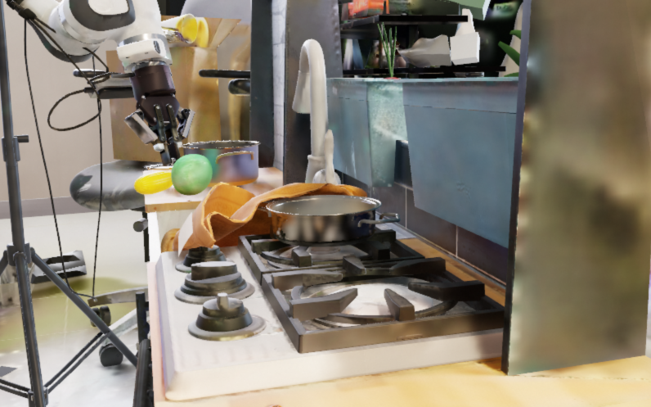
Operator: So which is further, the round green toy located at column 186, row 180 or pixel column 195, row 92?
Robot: It's pixel column 195, row 92.
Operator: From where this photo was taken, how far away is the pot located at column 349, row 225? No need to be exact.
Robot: Maybe 0.58 m.
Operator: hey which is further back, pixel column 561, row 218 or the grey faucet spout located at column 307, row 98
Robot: It would be the grey faucet spout located at column 307, row 98.
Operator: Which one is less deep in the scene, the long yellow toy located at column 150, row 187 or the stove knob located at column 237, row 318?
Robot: The stove knob, I think.
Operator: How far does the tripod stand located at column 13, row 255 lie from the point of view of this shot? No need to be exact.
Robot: I'd say 1.49 m.
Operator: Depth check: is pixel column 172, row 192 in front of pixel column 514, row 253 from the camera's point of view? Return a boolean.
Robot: False
